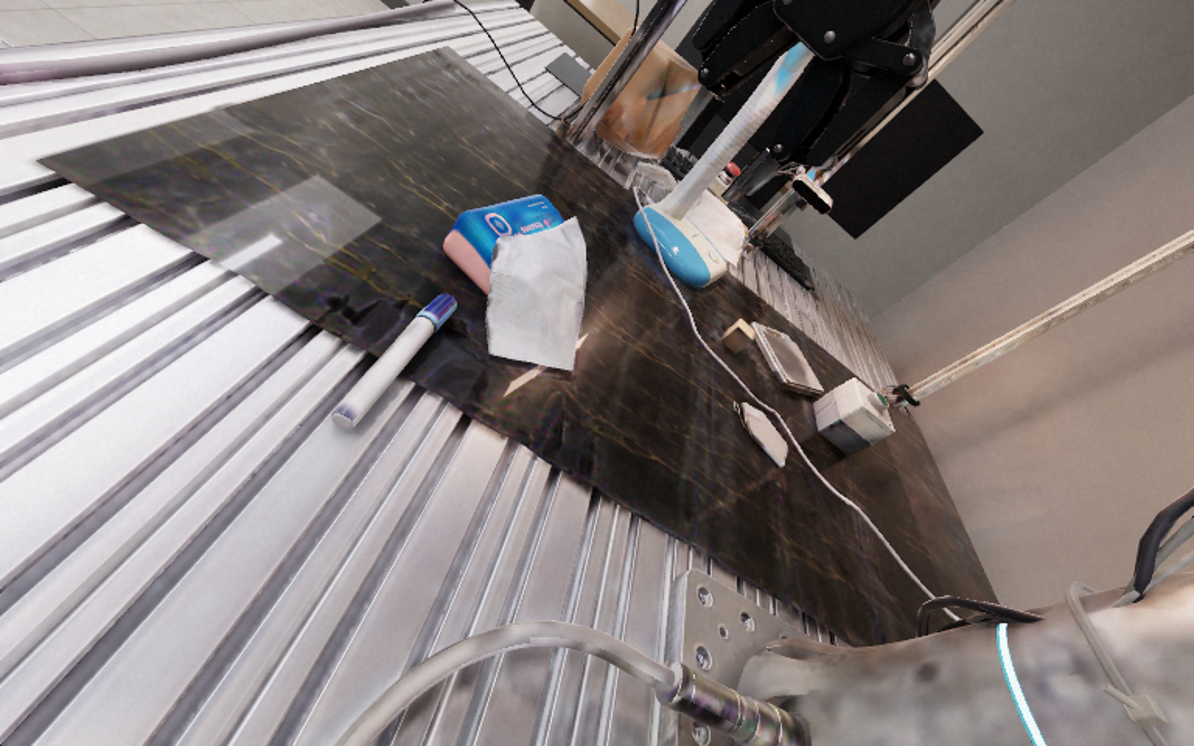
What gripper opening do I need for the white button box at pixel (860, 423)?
Something like 3.8 inches.
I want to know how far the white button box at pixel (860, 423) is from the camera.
About 27.1 inches from the camera.
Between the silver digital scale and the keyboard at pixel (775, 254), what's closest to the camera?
The silver digital scale is closest.
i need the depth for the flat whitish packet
Its depth is about 24.1 inches.
